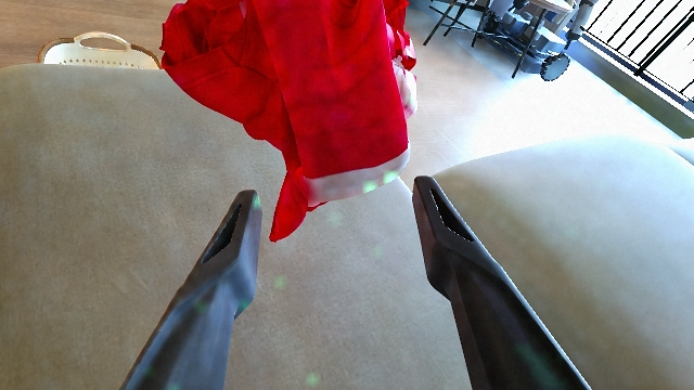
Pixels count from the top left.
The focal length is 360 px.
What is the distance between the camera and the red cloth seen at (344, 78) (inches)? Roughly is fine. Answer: 4
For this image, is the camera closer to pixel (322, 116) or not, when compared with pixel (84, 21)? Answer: yes
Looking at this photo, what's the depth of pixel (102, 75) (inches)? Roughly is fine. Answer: 19
